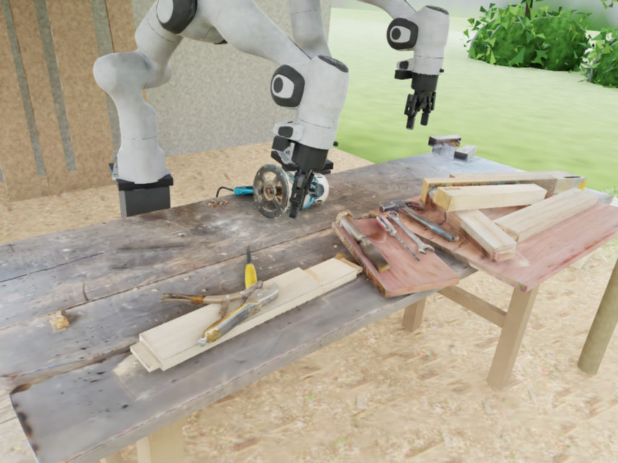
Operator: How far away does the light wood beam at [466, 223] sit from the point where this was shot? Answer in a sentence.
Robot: From the viewpoint of this photo, the light wood beam at [466, 223] is 4.5 feet away.
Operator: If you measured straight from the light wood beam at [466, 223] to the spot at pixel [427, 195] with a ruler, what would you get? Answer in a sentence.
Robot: A straight line from the light wood beam at [466, 223] to the spot at pixel [427, 195] would be 0.8 feet long.
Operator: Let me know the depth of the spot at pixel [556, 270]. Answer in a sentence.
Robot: In this image, the depth of the spot at pixel [556, 270] is roughly 4.1 feet.
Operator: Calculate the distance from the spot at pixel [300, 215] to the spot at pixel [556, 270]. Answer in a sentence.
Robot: The estimated distance from the spot at pixel [556, 270] to the spot at pixel [300, 215] is 2.3 feet.
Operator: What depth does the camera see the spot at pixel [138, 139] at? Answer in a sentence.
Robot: The camera is separated from the spot at pixel [138, 139] by 5.0 feet.
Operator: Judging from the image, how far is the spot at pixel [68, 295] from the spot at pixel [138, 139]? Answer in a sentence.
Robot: The real-world distance between the spot at pixel [68, 295] and the spot at pixel [138, 139] is approximately 2.1 feet.
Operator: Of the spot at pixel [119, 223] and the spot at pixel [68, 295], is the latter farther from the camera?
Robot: no
